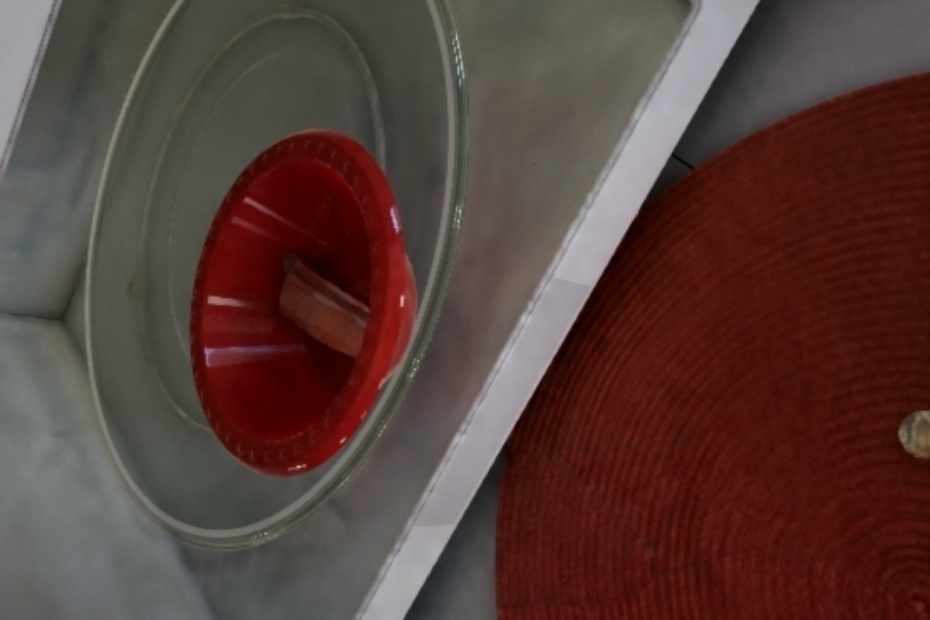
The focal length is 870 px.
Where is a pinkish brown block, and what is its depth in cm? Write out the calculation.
Location: (314, 292)
Edges: (305, 329), (334, 286)
Size in the image = sqrt((334 - 305)**2 + (329 - 286)**2) = 52 px
Real size ~ 2.4 cm
Distance from the camera = focal length * real size / size in the image = 870 * 2.4 / 52 = 40.2 cm
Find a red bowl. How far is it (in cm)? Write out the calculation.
Location: (275, 401)
Edges: (303, 131), (303, 472)
Size in the image = 472 - 131 = 341 px
Real size ~ 14.4 cm
Distance from the camera = focal length * real size / size in the image = 870 * 14.4 / 341 = 36.7 cm
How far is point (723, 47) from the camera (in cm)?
33.6
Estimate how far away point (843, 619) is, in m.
0.30
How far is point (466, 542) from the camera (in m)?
0.44
